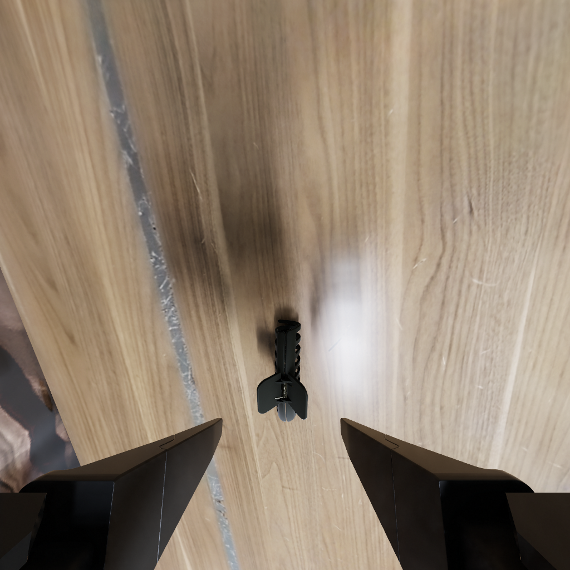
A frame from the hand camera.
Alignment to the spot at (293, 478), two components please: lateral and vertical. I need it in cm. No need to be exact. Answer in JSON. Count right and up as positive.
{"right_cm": 1, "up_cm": -16}
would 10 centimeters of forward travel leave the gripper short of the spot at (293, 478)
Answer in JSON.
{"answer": true}
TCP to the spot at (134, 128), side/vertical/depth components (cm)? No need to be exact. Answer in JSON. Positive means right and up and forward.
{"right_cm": -15, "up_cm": 26, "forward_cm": 2}
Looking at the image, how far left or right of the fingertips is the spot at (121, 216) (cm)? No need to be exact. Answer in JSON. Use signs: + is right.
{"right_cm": -19}
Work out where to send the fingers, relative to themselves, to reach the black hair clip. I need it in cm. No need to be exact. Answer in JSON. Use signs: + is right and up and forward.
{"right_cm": 0, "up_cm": 1, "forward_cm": 4}
